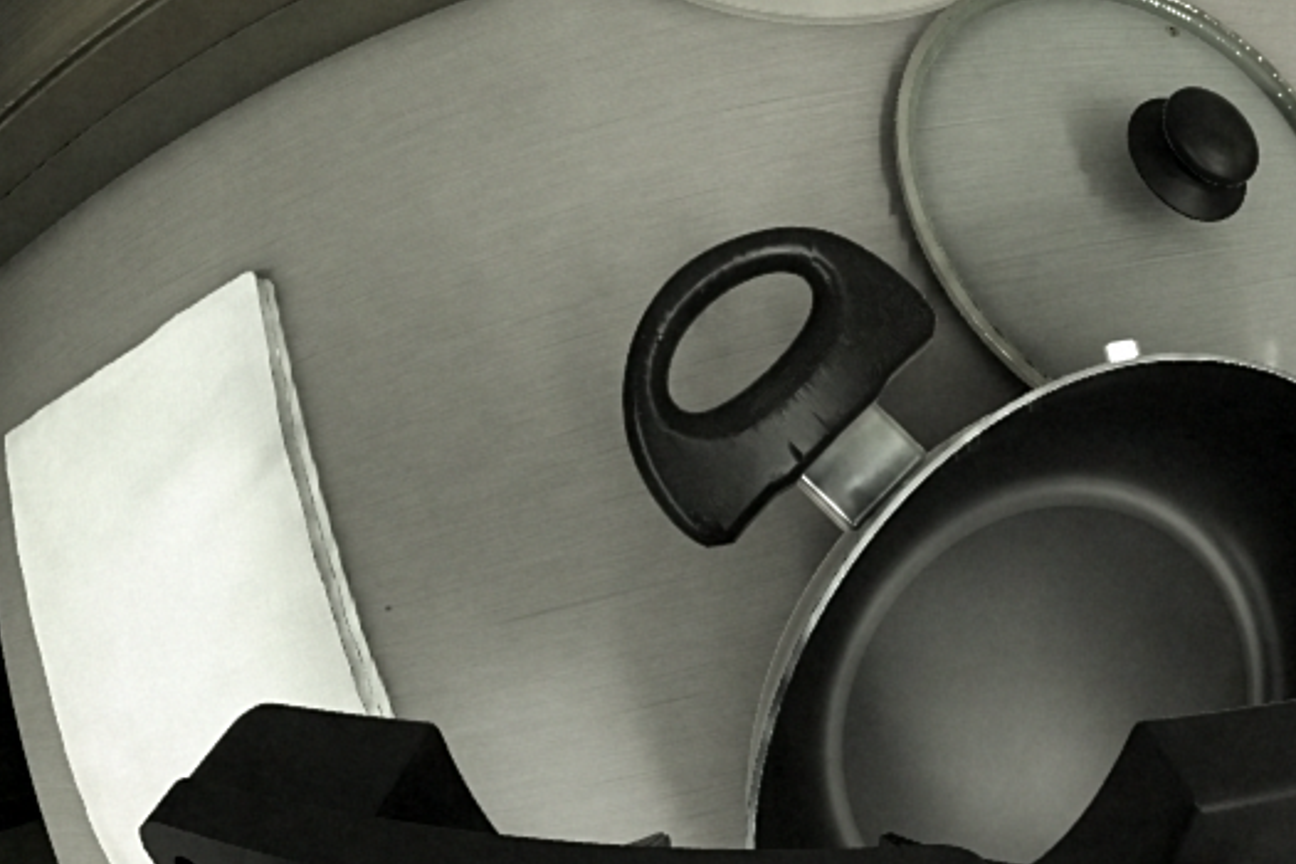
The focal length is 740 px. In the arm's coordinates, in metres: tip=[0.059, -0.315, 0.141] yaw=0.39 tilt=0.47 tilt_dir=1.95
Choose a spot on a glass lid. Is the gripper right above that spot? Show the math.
Glass lid: at (1060, 213)
Spot straight below the gripper: (770, 750)
Error right in the picture ≈ 0.110 m
Error up in the picture ≈ 0.193 m
Picture right, in the arm's axes = (cos(yaw), sin(yaw)) = (cos(0.39), sin(0.39)) = (0.925, 0.380)
Picture up, in the arm's axes = (-sin(yaw), cos(yaw)) = (-0.380, 0.925)
Move = error right × picture right + error up × picture up = 0.110 × (0.925, 0.380) + 0.193 × (-0.380, 0.925) = (0.028, 0.220) m
Goal = tip + move = (0.059, -0.315) + (0.028, 0.220) = (0.087, -0.095) m
Length of the move = √(0.028² + 0.220²) = 0.222 m
Lined up (within 0.02 m)? 0.222 ≥ 0.02, so no
